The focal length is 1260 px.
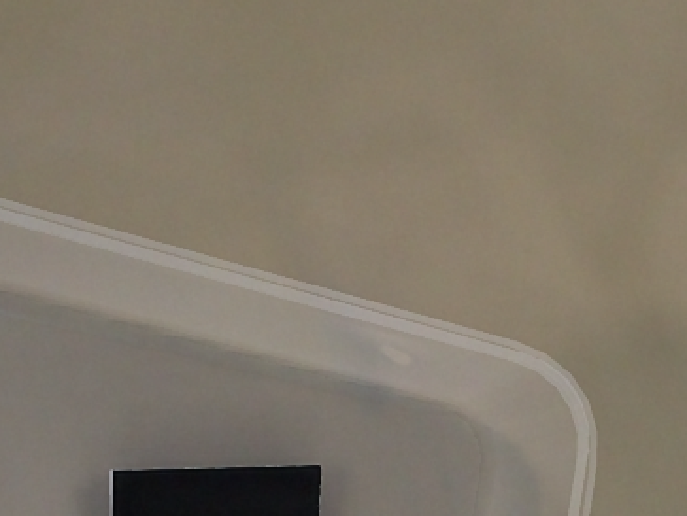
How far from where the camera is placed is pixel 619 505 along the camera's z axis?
8.86 inches

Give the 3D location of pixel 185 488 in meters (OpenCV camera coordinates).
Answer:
(-0.024, 0.036, 0.195)

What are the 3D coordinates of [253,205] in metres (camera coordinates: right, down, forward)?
(-0.016, -0.009, 0.232)

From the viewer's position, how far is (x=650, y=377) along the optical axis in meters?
0.236

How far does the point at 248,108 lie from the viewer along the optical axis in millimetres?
238

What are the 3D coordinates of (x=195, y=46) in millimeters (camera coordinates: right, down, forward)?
(-27, -39, 241)

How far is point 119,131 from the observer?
232 millimetres

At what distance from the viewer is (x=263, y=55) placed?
0.243 meters

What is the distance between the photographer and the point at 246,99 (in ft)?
0.784

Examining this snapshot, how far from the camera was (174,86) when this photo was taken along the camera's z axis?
0.237 m

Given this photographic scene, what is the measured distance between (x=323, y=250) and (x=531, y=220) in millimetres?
42

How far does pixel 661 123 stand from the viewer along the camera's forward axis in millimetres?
257

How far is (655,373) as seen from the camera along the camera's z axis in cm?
23.6

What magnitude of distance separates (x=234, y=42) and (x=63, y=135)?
0.037 metres
